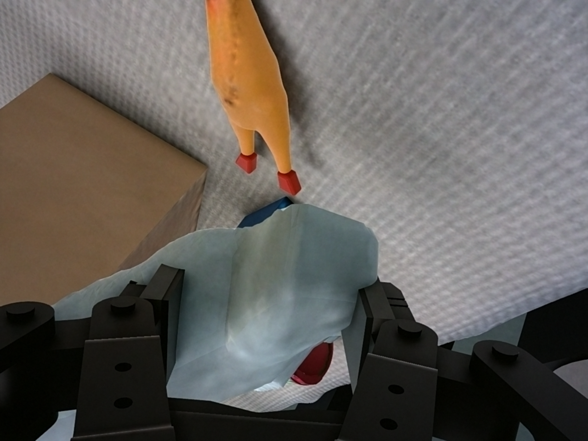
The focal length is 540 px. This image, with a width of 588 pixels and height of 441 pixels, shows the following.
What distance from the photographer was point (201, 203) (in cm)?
47.3

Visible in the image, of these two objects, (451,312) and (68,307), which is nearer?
(68,307)

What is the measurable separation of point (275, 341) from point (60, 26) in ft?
1.162

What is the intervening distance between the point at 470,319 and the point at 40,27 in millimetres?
391

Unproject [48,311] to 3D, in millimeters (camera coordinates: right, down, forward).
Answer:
(-49, 18, 107)

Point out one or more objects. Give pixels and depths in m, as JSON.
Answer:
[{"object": "orange toy", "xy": [263, 109], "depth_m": 0.304}]

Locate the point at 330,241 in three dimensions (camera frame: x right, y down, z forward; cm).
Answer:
(0.9, 0.5, 12.6)

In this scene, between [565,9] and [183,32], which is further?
[183,32]

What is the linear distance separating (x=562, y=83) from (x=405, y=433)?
0.219m

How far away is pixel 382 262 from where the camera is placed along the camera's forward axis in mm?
404

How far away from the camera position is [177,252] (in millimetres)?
139

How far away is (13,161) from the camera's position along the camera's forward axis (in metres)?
0.395

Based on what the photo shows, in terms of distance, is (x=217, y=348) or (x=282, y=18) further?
(x=282, y=18)

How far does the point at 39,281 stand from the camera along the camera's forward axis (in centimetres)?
35.7

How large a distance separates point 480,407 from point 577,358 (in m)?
0.321

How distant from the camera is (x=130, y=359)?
0.277ft

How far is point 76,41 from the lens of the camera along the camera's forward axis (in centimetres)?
39.6

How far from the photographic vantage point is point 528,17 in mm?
229
